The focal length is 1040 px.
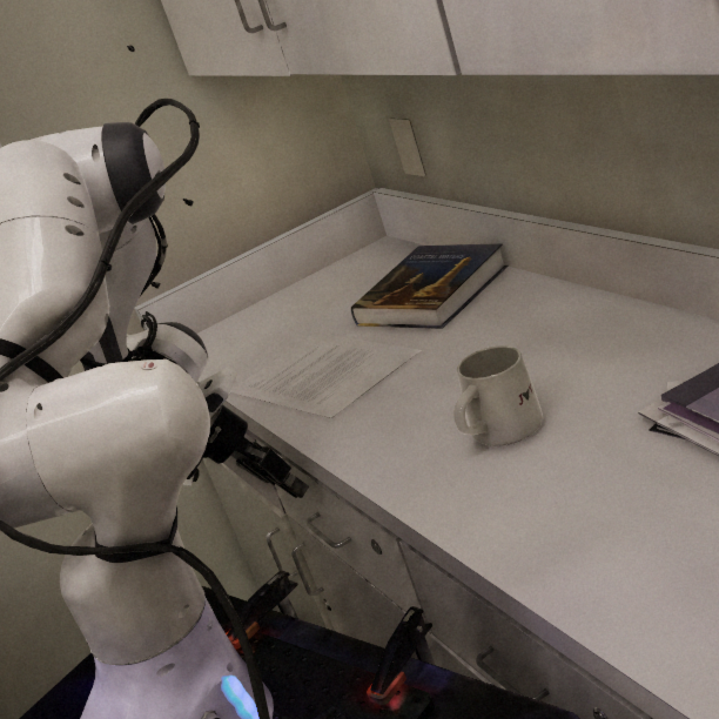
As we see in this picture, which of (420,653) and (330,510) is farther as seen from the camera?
(330,510)

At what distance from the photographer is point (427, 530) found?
1.285 m

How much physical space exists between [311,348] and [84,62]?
2.226 ft

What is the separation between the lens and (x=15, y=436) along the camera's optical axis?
814 mm

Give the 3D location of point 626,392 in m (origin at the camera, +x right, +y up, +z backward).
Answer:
(0.363, -0.046, -1.426)

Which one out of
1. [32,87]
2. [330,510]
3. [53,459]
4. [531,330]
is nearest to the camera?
[53,459]

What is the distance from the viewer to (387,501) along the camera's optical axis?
136.9cm

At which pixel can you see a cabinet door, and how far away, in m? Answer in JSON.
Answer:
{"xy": [321, 17], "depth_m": 1.452}

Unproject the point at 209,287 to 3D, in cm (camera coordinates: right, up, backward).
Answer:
(-30.6, 14.8, -211.7)

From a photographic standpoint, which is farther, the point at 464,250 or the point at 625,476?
the point at 464,250

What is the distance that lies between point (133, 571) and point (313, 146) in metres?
1.468

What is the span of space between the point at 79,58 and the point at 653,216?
3.512 feet

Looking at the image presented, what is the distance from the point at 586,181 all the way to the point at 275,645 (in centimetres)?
91.4

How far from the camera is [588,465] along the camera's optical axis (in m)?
1.303

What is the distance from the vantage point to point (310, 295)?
2.119 metres

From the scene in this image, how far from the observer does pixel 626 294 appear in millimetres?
1680

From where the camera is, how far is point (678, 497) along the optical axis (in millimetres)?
1195

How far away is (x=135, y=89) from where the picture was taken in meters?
1.973

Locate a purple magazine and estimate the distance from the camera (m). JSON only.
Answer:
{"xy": [718, 430], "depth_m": 1.243}

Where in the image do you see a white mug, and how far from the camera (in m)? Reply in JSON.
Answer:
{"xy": [495, 369], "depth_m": 1.449}
